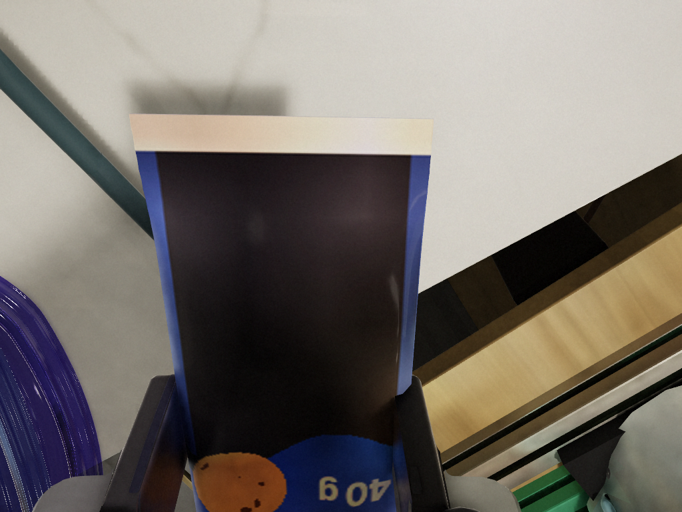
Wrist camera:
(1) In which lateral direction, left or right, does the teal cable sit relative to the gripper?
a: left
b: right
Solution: a
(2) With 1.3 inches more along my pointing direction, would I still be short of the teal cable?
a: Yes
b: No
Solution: a
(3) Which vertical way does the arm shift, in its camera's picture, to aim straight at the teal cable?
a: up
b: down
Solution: a
